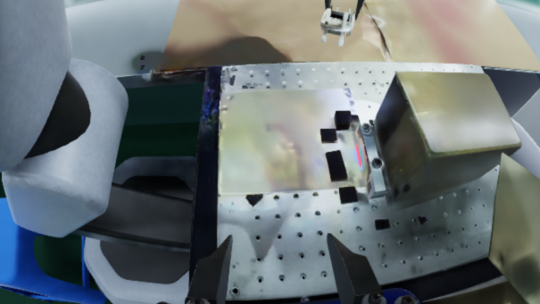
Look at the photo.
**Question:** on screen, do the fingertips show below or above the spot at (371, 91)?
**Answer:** Below.

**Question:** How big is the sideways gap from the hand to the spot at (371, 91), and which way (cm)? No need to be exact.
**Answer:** right: 16

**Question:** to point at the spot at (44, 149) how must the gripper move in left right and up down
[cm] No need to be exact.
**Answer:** left: 23 / up: 2

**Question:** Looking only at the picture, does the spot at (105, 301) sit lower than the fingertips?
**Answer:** Yes.

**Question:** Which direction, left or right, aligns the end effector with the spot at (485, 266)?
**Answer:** right

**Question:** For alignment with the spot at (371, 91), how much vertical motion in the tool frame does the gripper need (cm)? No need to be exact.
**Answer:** up: 5

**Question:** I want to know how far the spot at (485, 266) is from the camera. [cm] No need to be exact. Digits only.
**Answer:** 29

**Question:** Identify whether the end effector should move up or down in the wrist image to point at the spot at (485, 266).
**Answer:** down

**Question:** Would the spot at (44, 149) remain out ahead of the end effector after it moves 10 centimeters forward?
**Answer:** No.

